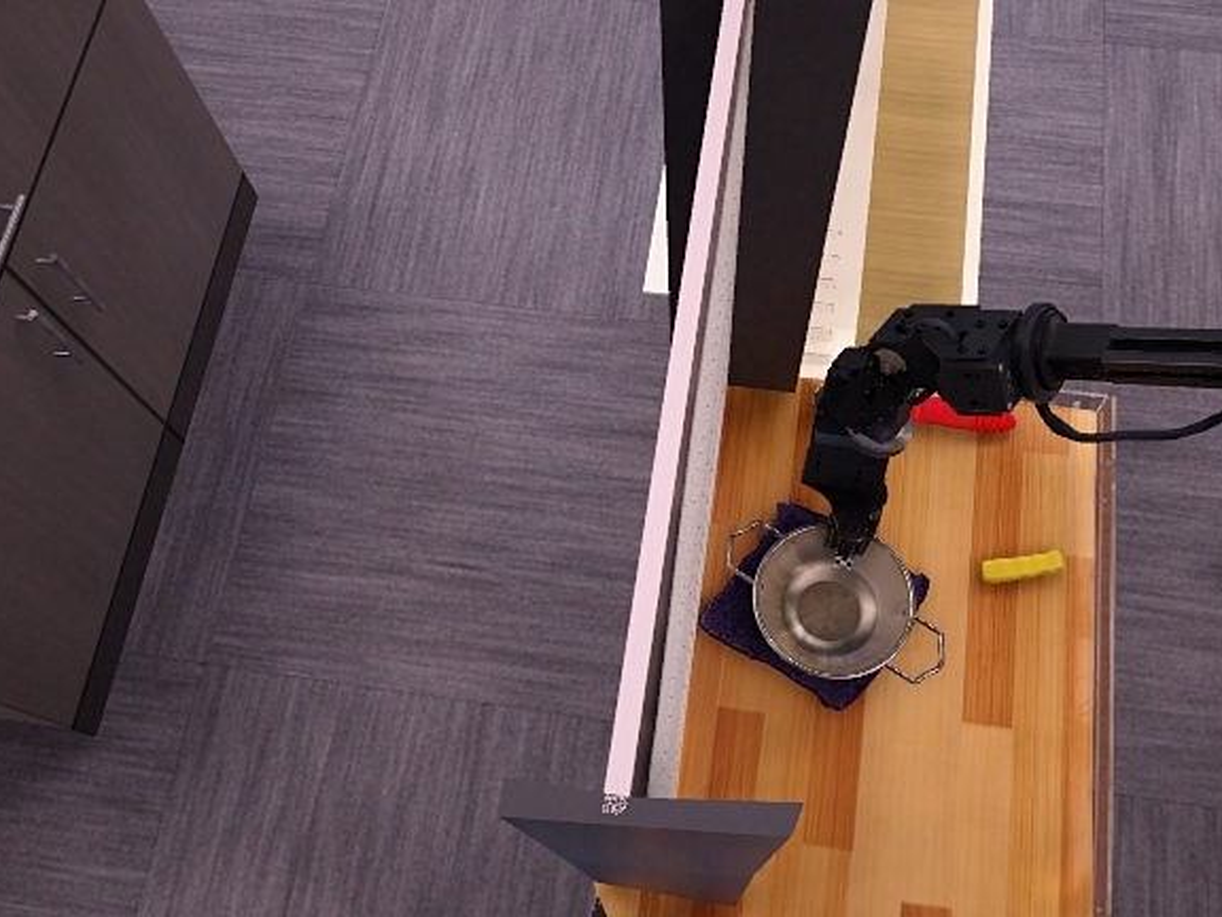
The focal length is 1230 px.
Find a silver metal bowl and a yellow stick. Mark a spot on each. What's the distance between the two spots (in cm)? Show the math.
Silver metal bowl: at (866, 633), depth ≈ 76.8 cm
Yellow stick: at (1008, 572), depth ≈ 78.5 cm
Difference across the image ≈ 10.1 cm
Depth difference = 78.5 − 76.8 = 1.7 cm
Straight-line distance = √(difference across the image² + depth difference²) = √(10.1² + 1.7²) = 10.2 cm
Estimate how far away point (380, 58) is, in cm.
171.4
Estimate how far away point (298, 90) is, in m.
1.70
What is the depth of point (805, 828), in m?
0.74
